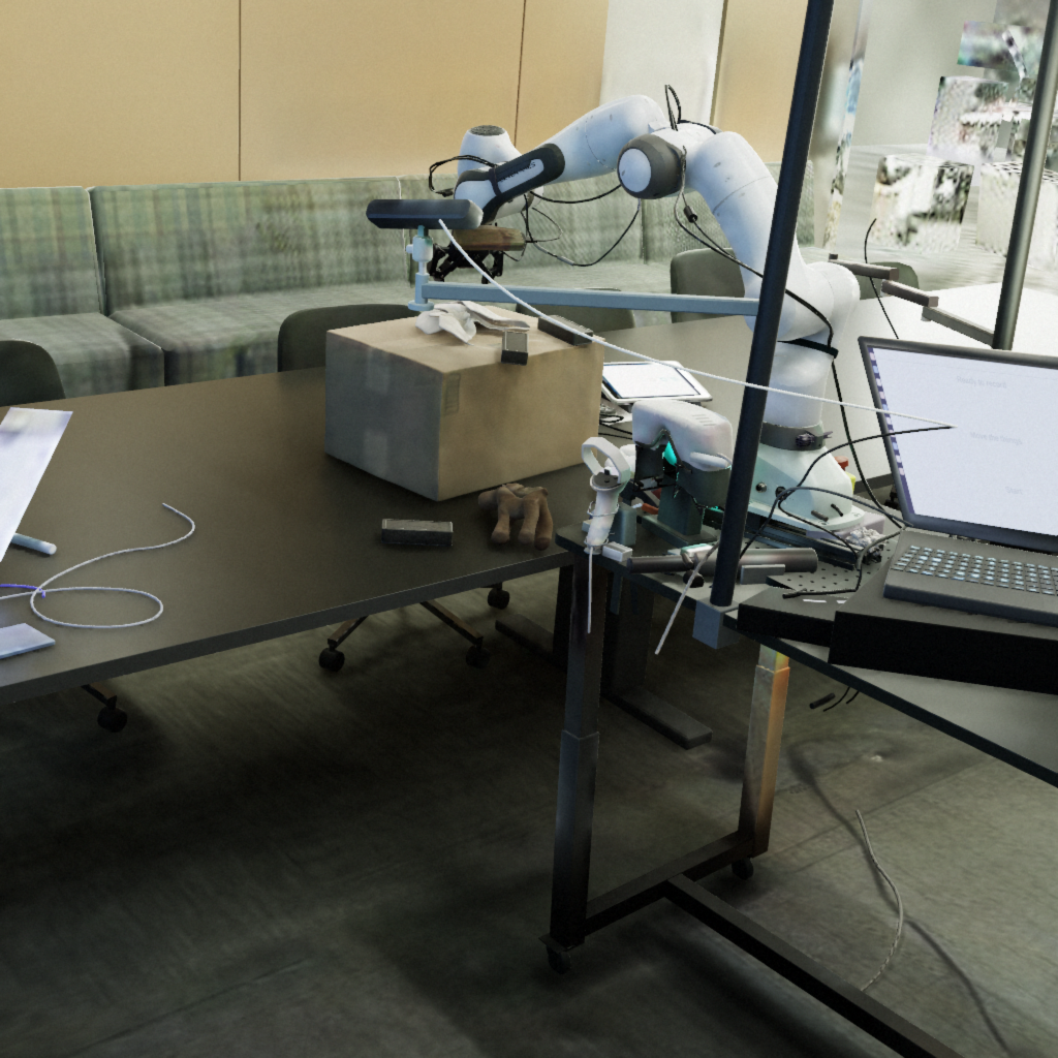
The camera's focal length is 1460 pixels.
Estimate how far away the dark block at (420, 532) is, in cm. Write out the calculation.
True size ≈ 12.5 cm
Edge pixels: (382, 531), (452, 534)
Size in the image = √((452 - 382)² + (534 - 531)²) = 70 px
Distance = focal length × true size / size in the image = 1460 × 12.5 / 70 = 260.7 cm
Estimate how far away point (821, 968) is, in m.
2.58
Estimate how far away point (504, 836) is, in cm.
307.5
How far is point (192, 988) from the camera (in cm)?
256.4
